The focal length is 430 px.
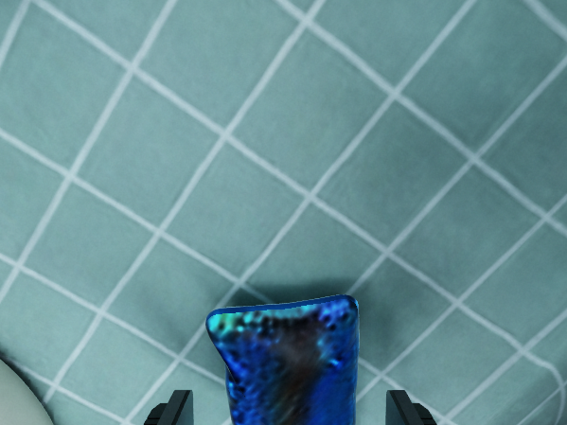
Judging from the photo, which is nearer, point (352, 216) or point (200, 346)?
point (352, 216)

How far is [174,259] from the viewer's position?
0.580 ft

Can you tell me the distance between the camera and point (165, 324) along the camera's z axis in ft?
0.62

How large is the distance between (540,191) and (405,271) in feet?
0.19

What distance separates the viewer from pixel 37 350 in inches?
7.63

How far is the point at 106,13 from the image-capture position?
14.4cm

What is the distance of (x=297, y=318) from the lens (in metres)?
0.16

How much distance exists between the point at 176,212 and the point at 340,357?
3.35 inches

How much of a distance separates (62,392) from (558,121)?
0.778 feet

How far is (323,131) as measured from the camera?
156 mm

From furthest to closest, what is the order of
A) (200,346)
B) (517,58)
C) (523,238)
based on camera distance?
1. (200,346)
2. (523,238)
3. (517,58)

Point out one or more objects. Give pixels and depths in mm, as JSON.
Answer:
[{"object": "blue snack packet", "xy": [262, 351], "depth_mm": 163}]

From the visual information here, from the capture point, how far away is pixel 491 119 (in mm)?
154

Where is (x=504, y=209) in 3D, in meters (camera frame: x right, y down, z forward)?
(0.086, -0.001, 0.167)

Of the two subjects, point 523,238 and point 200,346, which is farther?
point 200,346

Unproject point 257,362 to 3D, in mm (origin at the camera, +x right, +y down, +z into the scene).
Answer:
(-10, 57, 165)

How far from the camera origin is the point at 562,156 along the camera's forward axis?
0.16 meters
